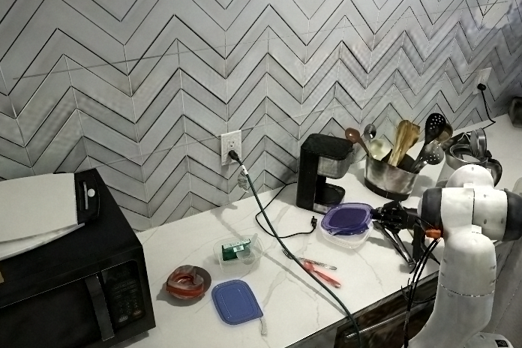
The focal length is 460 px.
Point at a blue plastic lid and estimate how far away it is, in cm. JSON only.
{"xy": [232, 306], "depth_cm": 134.6}
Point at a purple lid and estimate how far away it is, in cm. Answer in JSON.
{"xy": [361, 216], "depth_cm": 157.4}
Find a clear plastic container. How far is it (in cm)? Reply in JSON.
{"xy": [361, 238], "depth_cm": 161.6}
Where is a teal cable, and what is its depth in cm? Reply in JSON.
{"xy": [233, 154], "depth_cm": 158.2}
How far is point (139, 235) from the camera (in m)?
1.583
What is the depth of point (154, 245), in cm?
154.5
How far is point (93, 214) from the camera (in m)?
1.120
